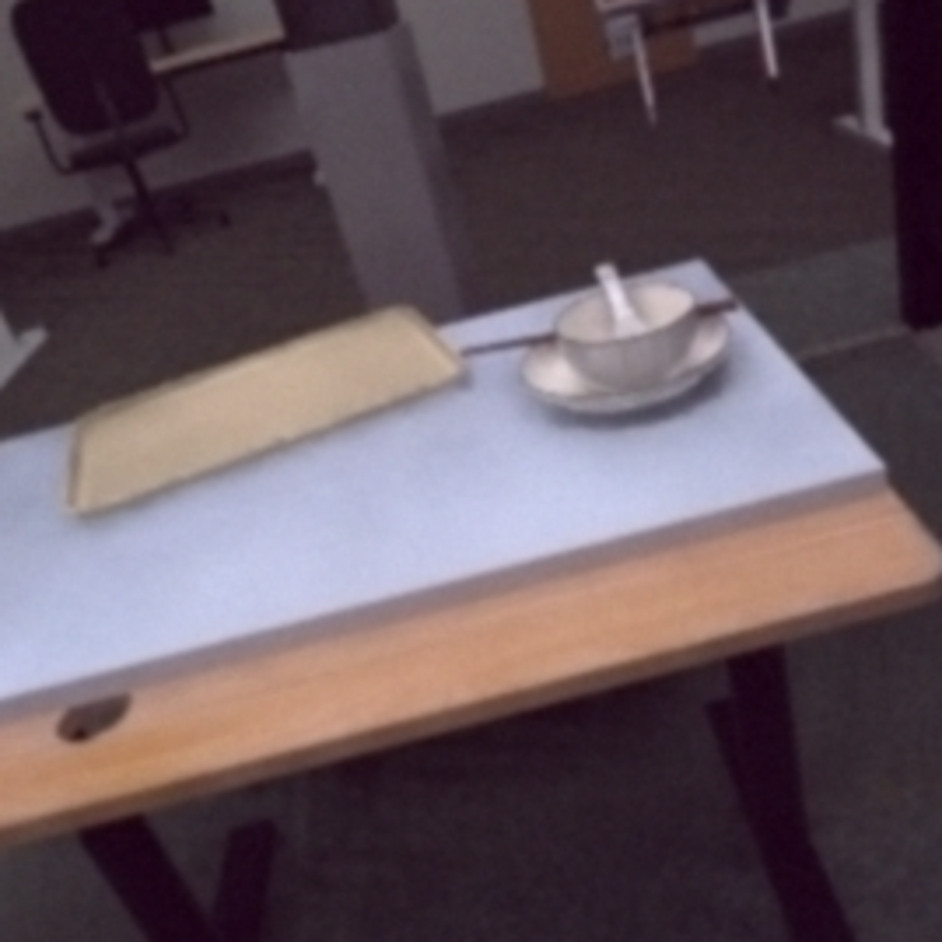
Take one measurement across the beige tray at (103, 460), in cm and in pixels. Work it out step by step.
Real size ≈ 38.8 cm
Edges: (66, 474), (440, 338)
Apparent size = √((440 - 66)² + (474 - 338)²) = 398 px
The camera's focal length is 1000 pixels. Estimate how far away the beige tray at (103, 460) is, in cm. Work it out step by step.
Depth = focal length × real size / apparent size = 1000 × 38.8 / 398 = 97.5 cm
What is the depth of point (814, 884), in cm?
107.6
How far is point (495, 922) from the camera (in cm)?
115.7
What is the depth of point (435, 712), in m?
0.589
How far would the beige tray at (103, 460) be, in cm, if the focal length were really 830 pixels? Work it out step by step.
Depth = focal length × real size / apparent size = 830 × 38.8 / 398 = 80.9 cm
